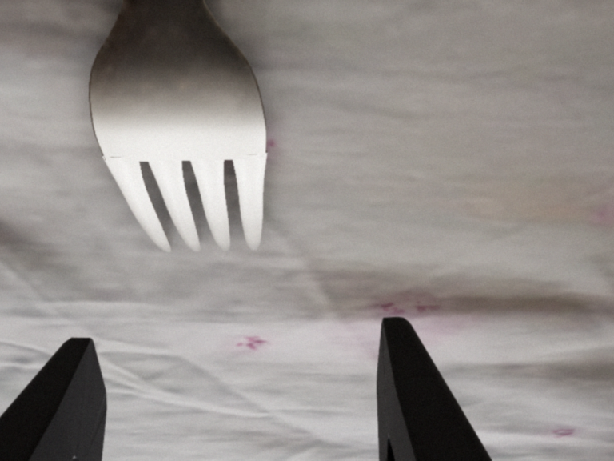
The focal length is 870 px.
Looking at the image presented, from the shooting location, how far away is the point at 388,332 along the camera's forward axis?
0.106 metres

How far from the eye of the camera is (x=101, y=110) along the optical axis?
4.54 inches

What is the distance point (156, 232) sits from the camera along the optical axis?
147 mm

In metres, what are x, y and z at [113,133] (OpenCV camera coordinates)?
(-0.026, -0.013, 0.119)

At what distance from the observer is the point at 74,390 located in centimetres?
10.4

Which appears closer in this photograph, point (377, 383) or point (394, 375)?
point (394, 375)

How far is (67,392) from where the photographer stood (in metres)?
0.101

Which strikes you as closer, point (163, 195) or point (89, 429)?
point (89, 429)

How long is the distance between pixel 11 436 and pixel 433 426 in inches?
1.74

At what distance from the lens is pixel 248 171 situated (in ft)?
0.417

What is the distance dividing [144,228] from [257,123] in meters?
0.037

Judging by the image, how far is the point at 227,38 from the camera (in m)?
0.108

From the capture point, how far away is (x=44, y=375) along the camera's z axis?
103 millimetres

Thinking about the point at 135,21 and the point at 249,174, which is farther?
the point at 249,174

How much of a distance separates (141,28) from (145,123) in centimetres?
1.5

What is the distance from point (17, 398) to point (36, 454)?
1.0 centimetres

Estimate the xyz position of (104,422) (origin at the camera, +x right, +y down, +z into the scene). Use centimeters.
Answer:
(-2.8, 2.6, 11.9)
